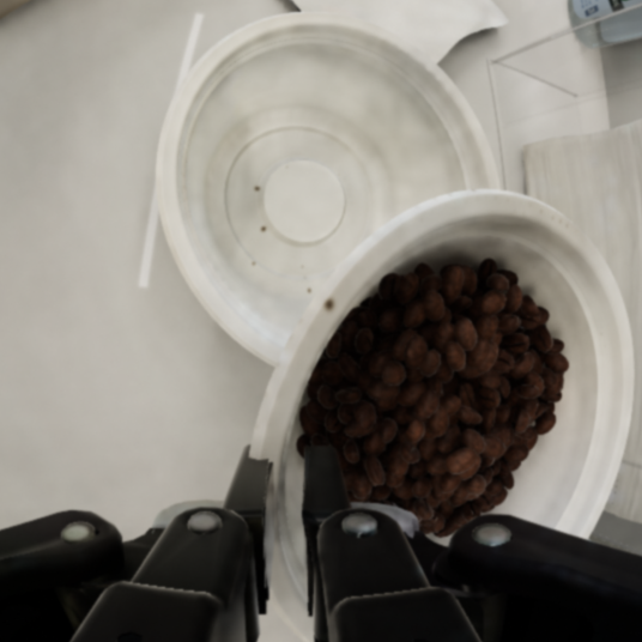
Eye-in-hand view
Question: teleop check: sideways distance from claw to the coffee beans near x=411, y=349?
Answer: Right: 3.5 cm.

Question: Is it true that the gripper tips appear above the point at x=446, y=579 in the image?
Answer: Yes.

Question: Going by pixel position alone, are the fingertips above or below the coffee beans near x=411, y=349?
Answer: Below.

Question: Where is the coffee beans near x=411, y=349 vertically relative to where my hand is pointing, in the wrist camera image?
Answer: Up: 3.0 cm.

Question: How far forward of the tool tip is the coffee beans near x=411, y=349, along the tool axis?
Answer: 2.4 cm.

